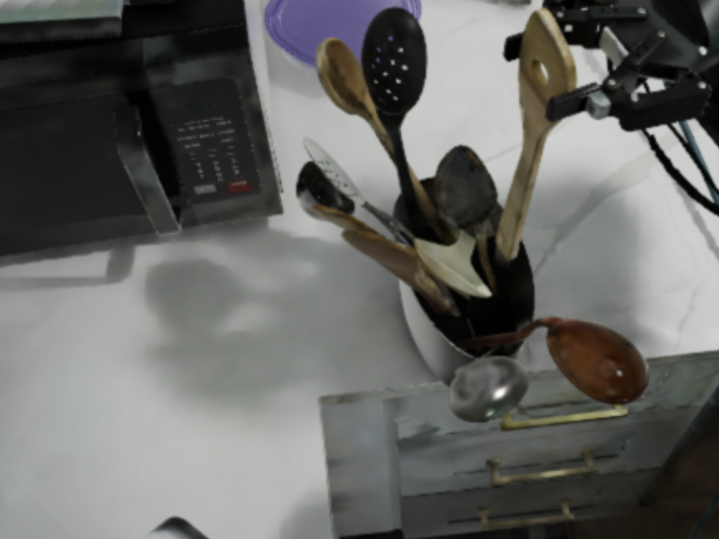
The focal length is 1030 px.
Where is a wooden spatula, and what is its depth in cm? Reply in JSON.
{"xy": [563, 72], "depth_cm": 70.2}
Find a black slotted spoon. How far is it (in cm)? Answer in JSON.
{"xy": [385, 102], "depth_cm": 93.9}
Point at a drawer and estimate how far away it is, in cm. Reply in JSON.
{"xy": [629, 451], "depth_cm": 143.4}
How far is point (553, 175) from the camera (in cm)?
120.3
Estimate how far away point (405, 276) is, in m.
0.93
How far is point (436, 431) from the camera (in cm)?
128.5
